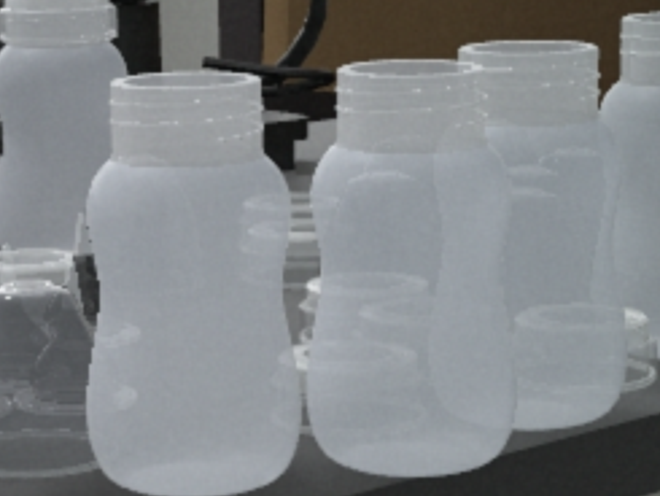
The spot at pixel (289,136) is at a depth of 45.7 inches.
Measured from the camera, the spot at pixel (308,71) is 45.1 inches away.
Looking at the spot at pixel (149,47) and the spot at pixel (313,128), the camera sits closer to the spot at pixel (149,47).
